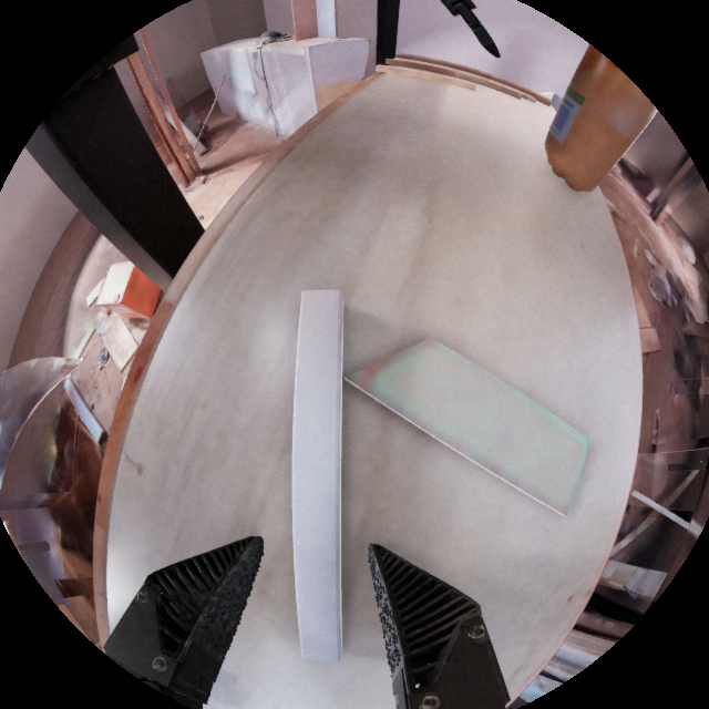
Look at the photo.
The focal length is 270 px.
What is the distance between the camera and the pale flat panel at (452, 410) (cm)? 12.8 centimetres.
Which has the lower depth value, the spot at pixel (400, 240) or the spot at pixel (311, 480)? The spot at pixel (311, 480).
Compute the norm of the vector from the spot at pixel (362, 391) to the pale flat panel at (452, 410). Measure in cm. 4.7 centimetres.
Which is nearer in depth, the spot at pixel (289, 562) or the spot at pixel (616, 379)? The spot at pixel (289, 562).
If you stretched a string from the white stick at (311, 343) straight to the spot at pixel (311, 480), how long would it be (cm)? 6.2 centimetres.
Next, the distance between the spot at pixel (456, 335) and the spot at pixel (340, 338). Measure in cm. 6.7 centimetres.
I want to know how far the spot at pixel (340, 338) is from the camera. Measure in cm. 12.7 centimetres.
